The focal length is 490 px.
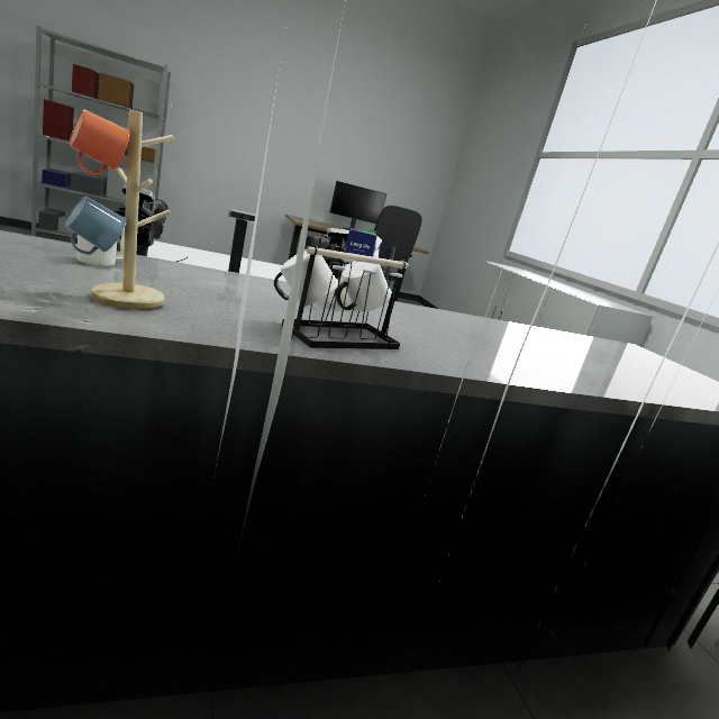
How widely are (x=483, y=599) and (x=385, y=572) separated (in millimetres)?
319

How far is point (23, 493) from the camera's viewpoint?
829mm

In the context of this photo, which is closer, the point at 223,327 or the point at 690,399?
the point at 223,327

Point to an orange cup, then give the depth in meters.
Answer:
[112,139], 0.792 meters

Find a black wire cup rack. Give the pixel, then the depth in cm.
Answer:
(315,251), 91.2 cm

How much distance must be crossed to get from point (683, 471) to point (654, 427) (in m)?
0.209

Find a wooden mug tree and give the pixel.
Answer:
(118,292)

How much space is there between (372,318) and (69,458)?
0.742 m

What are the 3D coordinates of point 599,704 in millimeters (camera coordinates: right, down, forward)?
(659, 949, 1338)

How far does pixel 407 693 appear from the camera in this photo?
48.58 inches

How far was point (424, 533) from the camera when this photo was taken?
1.117 metres

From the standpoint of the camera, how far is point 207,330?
87.7cm

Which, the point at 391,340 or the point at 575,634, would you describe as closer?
the point at 391,340

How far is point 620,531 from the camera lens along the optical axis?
4.308 feet

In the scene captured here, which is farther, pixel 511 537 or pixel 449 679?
pixel 449 679

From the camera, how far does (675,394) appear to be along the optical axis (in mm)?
1284

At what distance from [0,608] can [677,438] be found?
5.013 feet

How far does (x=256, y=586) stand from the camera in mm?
1043

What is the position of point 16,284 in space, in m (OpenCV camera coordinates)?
(-0.608, -0.132, 0.863)

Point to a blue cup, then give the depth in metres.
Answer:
[98,230], 0.832 metres

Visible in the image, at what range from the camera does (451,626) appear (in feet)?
4.162
